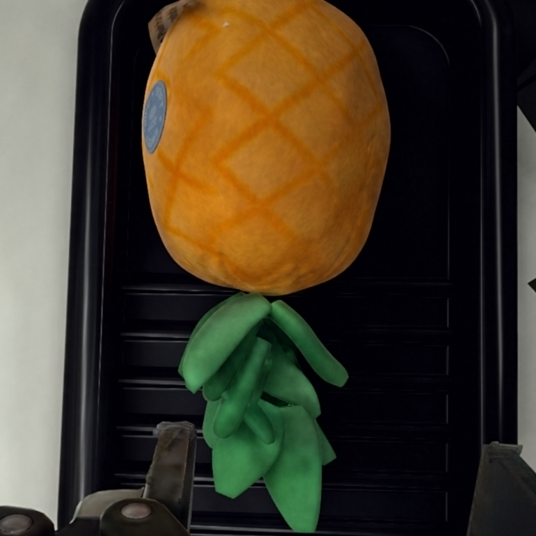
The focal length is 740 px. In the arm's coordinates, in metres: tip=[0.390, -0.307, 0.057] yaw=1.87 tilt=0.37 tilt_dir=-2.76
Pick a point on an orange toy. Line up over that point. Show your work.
Orange toy: pixel (283, 174)
Where the gripper would land: (300, 454)
Error right in the image ≈ -0.013 m
Error up in the image ≈ 0.078 m
Image right, in the arm's axes = (cos(yaw), sin(yaw)) = (cos(1.87), sin(1.87)) = (-0.295, 0.956)
Image up, in the arm's axes = (-sin(yaw), cos(yaw)) = (-0.956, -0.295)
Move = error right * image right + error up * image up = -0.013 * (-0.295, 0.956) + 0.078 * (-0.956, -0.295) = (-0.071, -0.035) m
New position = tip + move = (0.390, -0.307) + (-0.071, -0.035) = (0.319, -0.342) m
Distance to move = sqrt((-0.071)^2 + (-0.035)^2) = 0.079 m
Lined up already (within 0.02 m)? 0.079 >= 0.02, so no
